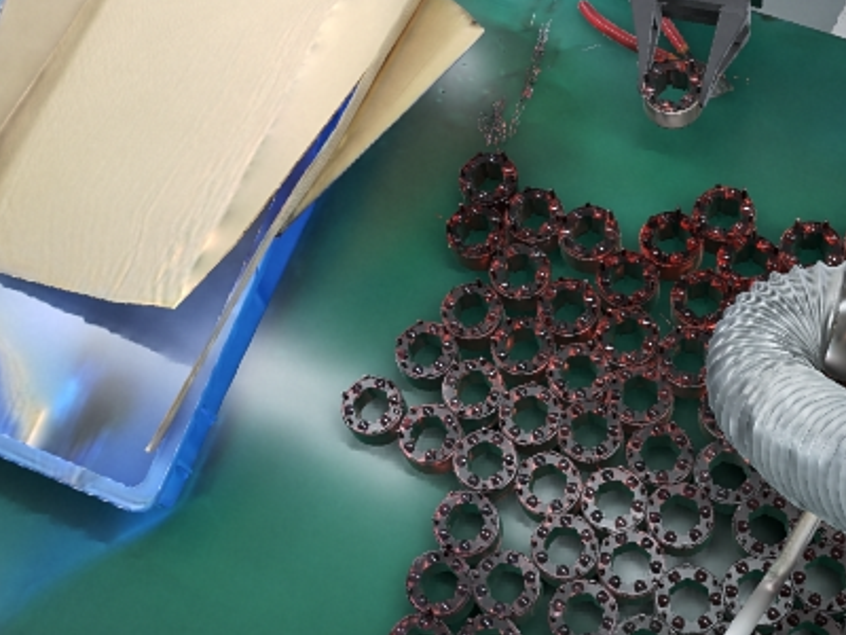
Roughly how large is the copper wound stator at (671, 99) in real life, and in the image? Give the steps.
Physical size ≈ 5.6 cm
Edge pixels: (671, 59), (671, 129)
Apparent size = 129 − 59 = 70 px
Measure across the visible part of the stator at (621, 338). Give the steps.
Physical size ≈ 4.8 cm
Edge pixels: (596, 344), (659, 331)
Apparent size = √((659 − 596)² + (344 − 331)²) = 64 px
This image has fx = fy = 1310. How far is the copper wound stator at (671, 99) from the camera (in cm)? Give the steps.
Distance = focal length × physical size ÷ apparent size = 1310 × 5.6 ÷ 70 = 104.8 cm
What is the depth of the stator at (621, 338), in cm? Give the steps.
Distance = focal length × physical size ÷ apparent size = 1310 × 4.8 ÷ 64 = 98.2 cm
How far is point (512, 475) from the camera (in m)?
0.97
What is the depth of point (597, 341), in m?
1.01
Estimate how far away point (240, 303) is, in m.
1.03
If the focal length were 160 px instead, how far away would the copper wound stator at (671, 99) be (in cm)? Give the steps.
Distance = focal length × physical size ÷ apparent size = 160 × 5.6 ÷ 70 = 12.8 cm
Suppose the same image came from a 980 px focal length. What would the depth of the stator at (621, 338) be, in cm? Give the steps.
Distance = focal length × physical size ÷ apparent size = 980 × 4.8 ÷ 64 = 73.5 cm
